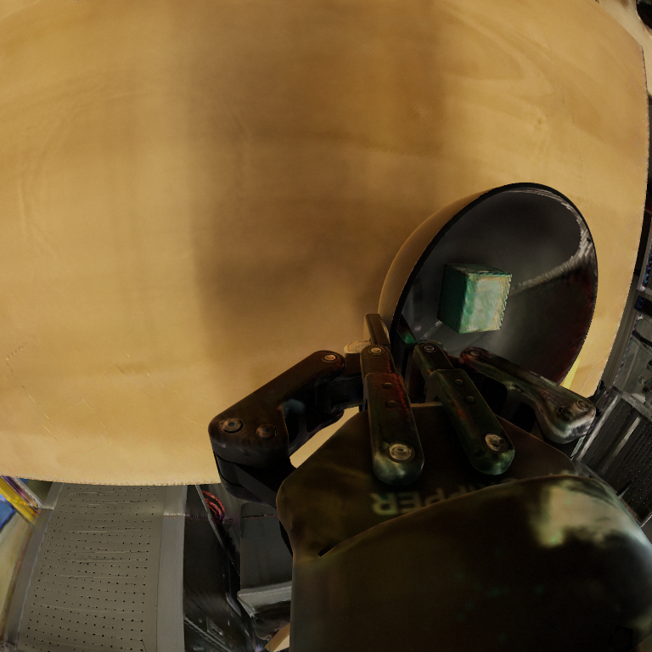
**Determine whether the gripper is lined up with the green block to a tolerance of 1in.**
Nope

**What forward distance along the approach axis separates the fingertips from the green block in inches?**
0.9in

